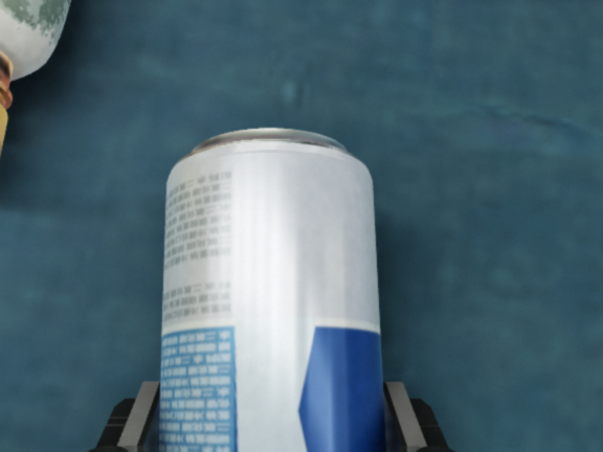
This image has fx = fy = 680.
Find the distance between point (403, 84) and the camera.
26.5 cm
How far off is point (315, 289) from point (151, 383)?
6.2 cm
Estimate how far point (49, 28) lies from point (21, 251) in the physical scene.
7.9 cm
what depth is point (389, 211) at
25.1 cm
How far off is point (389, 211) from point (385, 134)?
3.1 cm
Let me know the depth of point (21, 251).
24.2 cm
Depth reading at point (49, 28)?
22.7 cm
From the camera, how far is point (151, 383)?
20.1 cm
